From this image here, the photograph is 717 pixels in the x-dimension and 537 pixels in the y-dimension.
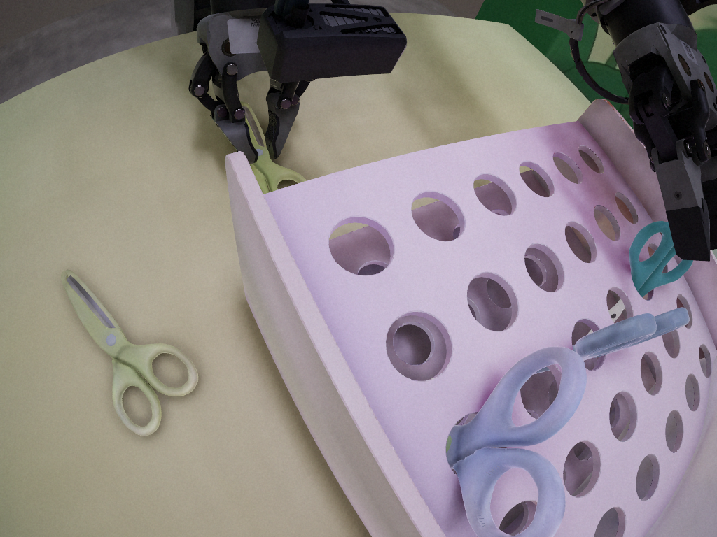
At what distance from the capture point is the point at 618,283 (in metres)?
0.163

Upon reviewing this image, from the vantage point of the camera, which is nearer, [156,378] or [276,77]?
[276,77]

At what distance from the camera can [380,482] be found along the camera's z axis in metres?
0.081

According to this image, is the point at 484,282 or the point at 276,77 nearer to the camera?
the point at 276,77

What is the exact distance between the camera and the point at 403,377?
11.6 centimetres

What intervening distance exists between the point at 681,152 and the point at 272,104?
10.39 inches

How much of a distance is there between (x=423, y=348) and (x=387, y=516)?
0.484ft

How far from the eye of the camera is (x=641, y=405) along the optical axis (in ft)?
0.437

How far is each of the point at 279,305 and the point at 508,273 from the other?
0.098m

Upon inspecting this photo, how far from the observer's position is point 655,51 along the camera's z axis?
107mm

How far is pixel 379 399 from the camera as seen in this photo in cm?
11.1

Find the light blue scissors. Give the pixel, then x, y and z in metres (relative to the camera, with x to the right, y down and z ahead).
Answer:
(470,472), at (0.037, 0.067, 0.099)

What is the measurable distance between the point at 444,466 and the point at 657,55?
0.757ft

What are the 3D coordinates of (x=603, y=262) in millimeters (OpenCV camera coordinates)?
(138, -3, 166)

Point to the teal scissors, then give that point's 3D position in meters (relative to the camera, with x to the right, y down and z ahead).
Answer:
(645, 270), at (0.171, 0.001, 0.162)

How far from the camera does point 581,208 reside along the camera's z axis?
7.08 inches

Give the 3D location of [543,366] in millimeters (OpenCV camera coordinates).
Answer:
(59, 32, 100)

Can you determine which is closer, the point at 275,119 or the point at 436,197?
the point at 436,197

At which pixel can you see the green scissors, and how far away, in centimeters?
(124,360), 18.5 centimeters

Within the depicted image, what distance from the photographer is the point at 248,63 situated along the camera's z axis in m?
0.205
